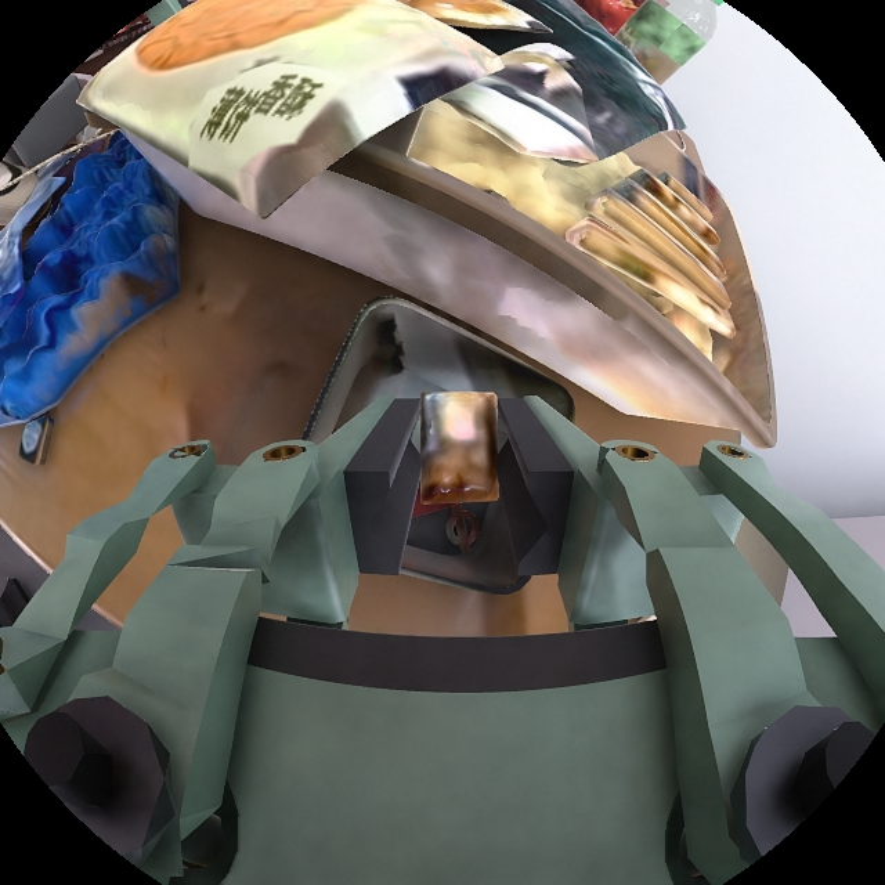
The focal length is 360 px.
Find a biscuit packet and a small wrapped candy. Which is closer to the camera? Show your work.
Biscuit packet: at (325, 73), depth ≈ 4.8 cm
Small wrapped candy: at (452, 463), depth ≈ 10.0 cm
Comparison: 4.8 < 10.0
Answer: biscuit packet
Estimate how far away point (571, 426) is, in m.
0.07
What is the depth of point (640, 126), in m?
0.12
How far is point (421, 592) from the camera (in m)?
0.14
